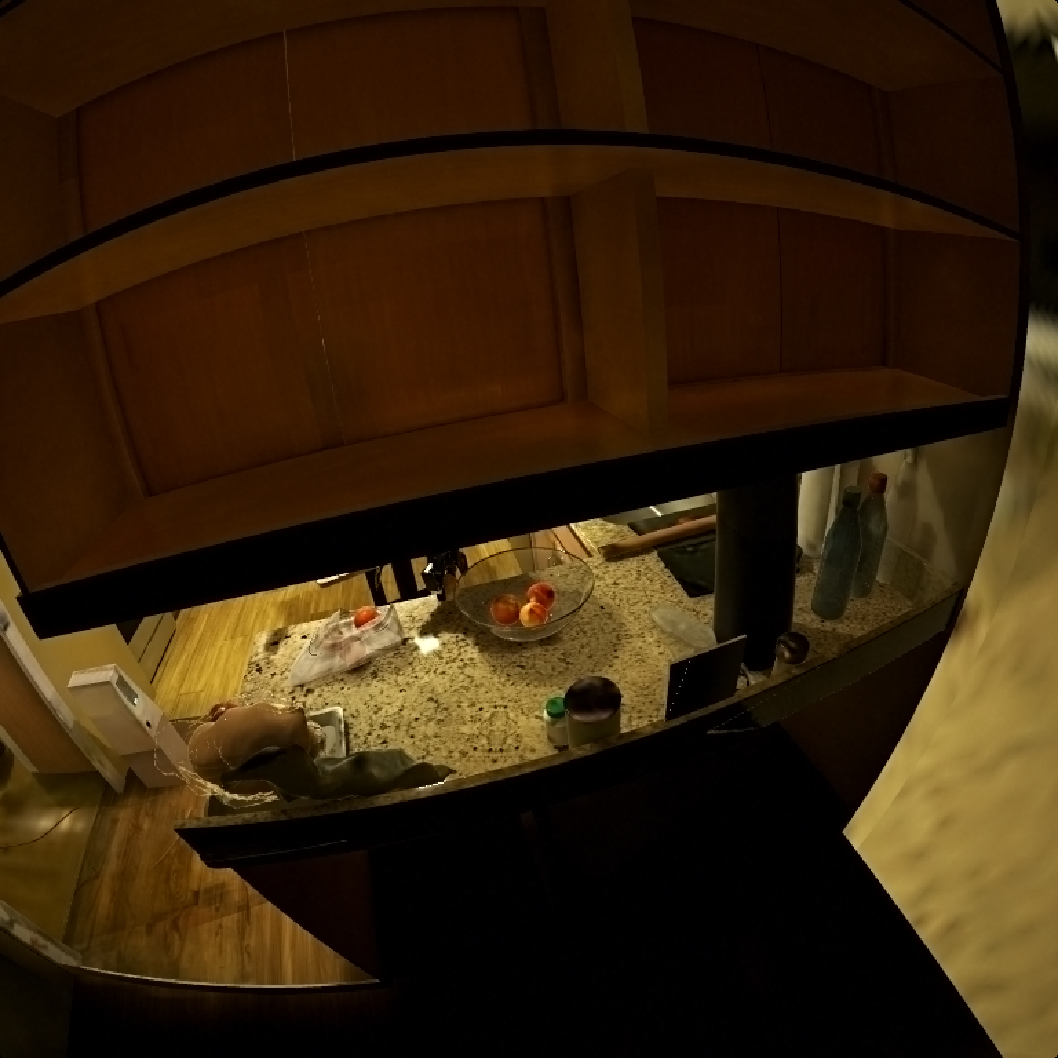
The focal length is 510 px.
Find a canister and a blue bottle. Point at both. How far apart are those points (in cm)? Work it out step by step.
Canister: at (601, 712), depth ≈ 69.5 cm
Blue bottle: at (845, 536), depth ≈ 88.7 cm
Difference in the image plane ≈ 57.9 cm
Depth difference = 88.7 - 69.5 = 19.2 cm
Total distance = sqrt(difference in the image plane^2 + depth difference^2) = sqrt(57.9^2 + 19.2^2) = 61.0 cm
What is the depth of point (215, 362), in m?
0.61
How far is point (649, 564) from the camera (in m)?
1.27
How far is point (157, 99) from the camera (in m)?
0.40
